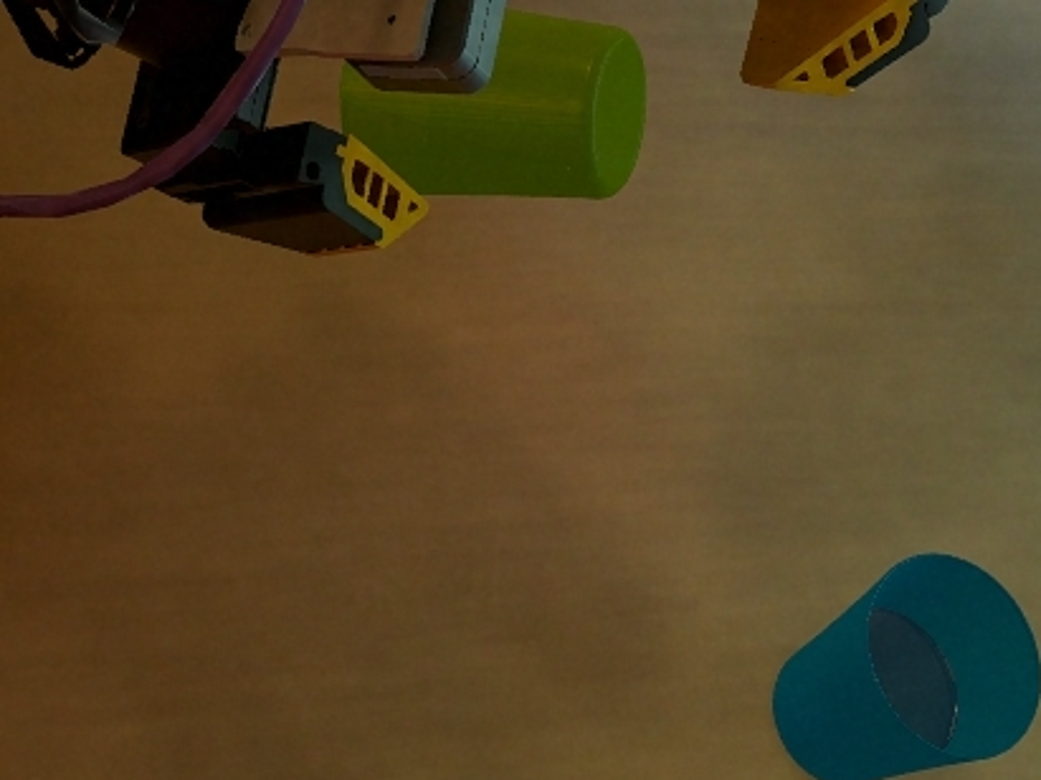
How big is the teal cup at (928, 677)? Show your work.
Real span ≈ 10.0 cm
Edge pixels: (815, 777), (1015, 602)
Span in pixels = √((1015 - 815)² + (777 - 602)²) = 266 px
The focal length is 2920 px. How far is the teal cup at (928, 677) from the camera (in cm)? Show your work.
Depth = focal length × real span / span in pixels = 2920 × 10.0 / 266 = 109.8 cm
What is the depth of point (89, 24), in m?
0.815
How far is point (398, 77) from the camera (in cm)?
87.4
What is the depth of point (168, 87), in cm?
92.7
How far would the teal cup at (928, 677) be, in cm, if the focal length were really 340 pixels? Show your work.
Depth = focal length × real span / span in pixels = 340 × 10.0 / 266 = 12.8 cm
